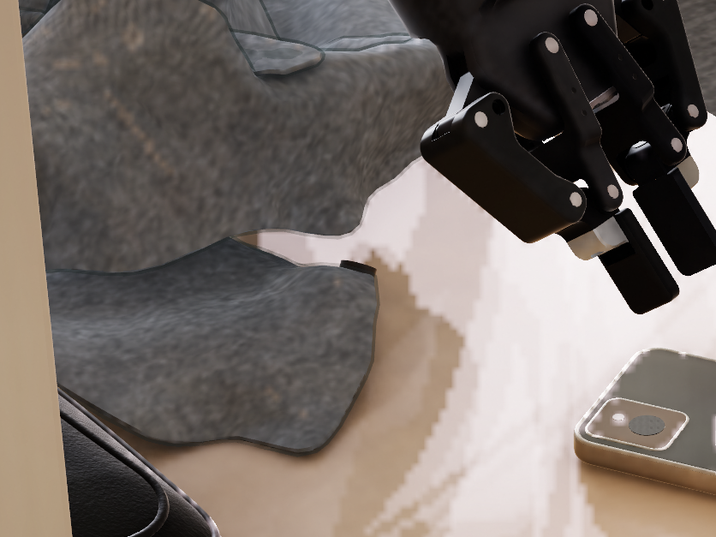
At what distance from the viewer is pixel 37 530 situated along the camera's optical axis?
837 millimetres

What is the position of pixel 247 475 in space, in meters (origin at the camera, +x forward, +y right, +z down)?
(1.410, -0.041, 0.078)

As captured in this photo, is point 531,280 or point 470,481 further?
point 531,280

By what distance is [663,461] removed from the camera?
138.7 centimetres

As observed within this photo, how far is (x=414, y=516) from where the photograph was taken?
4.535 ft

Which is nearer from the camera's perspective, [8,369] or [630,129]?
[8,369]

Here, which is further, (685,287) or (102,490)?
(685,287)

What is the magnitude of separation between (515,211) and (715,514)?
0.141 m

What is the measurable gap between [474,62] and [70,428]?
0.193m

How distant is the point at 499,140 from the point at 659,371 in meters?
0.164

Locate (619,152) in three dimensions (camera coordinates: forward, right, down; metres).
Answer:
(1.380, 0.096, -0.043)

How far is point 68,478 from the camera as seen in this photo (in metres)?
1.294

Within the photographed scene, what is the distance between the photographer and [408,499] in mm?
1392

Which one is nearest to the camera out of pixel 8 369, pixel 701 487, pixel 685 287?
pixel 8 369

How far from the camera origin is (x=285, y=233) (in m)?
1.563

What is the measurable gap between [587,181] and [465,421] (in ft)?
0.448

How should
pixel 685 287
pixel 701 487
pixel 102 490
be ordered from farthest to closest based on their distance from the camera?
pixel 685 287, pixel 701 487, pixel 102 490

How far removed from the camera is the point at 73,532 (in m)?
1.270

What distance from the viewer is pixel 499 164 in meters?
1.315

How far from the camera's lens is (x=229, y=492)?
140.1cm

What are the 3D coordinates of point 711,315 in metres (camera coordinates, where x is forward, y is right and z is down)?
(1.493, 0.141, 0.019)

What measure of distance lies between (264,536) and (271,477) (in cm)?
3.8

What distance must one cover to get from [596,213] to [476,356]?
148 mm
